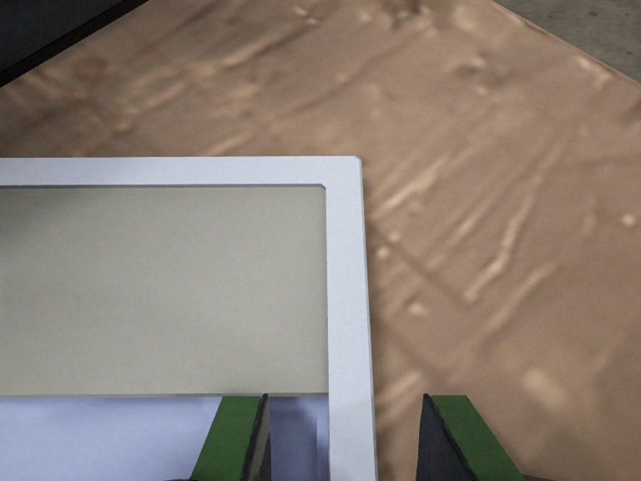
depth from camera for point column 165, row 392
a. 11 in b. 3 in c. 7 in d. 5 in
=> d
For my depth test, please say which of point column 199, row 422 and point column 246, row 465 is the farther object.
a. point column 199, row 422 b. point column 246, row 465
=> a
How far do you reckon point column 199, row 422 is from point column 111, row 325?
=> 1 in.
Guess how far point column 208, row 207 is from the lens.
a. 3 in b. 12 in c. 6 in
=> c
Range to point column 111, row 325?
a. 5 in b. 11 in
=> a
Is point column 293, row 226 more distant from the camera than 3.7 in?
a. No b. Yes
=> b
